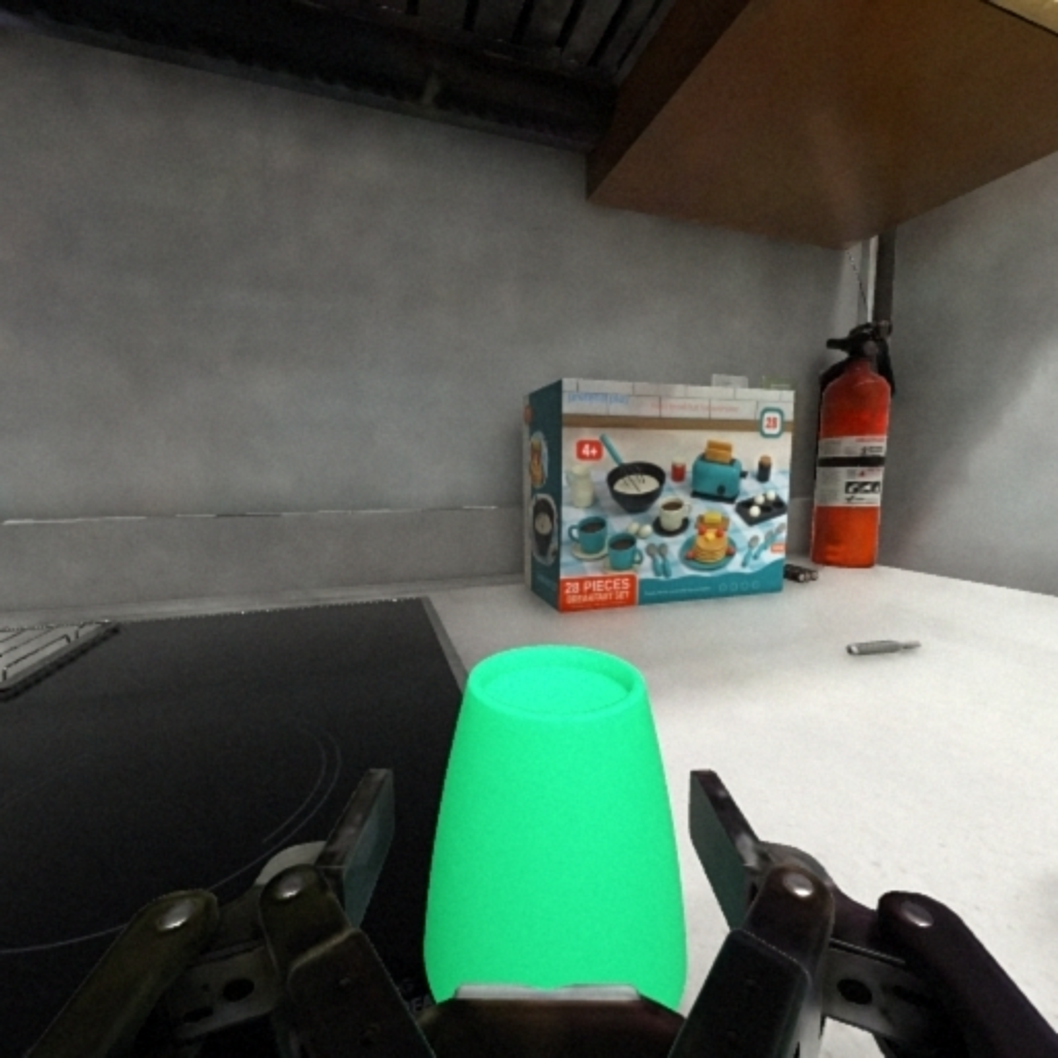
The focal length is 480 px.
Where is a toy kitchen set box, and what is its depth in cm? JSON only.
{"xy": [685, 527], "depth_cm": 53.1}
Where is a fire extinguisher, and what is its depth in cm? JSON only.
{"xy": [850, 395], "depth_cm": 69.6}
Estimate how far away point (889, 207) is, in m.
0.651
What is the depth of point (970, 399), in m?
0.684
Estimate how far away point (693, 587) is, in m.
0.544
